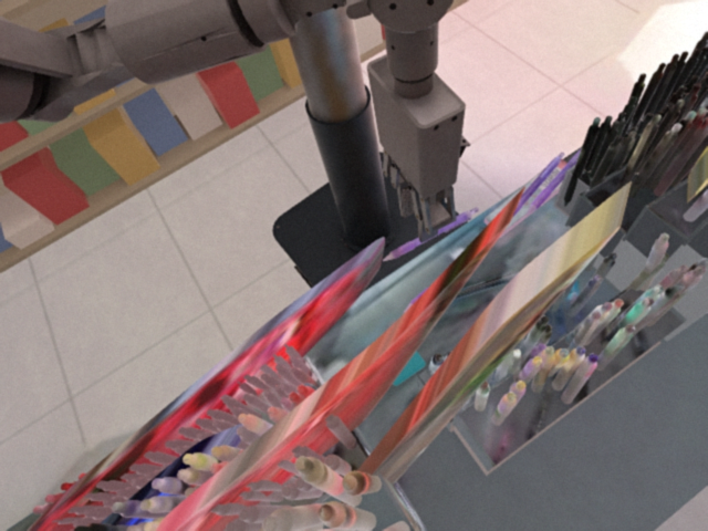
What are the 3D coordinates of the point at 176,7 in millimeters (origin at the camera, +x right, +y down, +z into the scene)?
(-105, -153, 273)

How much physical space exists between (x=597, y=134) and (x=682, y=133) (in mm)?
94

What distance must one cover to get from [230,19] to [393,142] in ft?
0.670

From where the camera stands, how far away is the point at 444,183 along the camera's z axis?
0.435m

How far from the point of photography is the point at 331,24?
2.754ft

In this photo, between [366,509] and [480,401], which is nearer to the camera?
[366,509]

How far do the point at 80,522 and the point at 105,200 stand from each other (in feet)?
6.002

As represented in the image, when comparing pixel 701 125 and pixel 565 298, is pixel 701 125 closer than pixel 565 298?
Yes

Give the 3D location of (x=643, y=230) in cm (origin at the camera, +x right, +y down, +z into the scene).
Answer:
(27.4, -3.3, 43.5)

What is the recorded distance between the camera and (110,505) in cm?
39.5

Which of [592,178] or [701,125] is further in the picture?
[592,178]

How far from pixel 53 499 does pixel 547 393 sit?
44.2cm

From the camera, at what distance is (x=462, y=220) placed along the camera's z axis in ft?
1.989

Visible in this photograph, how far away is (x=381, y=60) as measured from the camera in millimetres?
407

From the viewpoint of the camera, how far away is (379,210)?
1.370 m

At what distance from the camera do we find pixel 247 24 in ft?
0.922

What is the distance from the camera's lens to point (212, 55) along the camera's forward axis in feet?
0.960
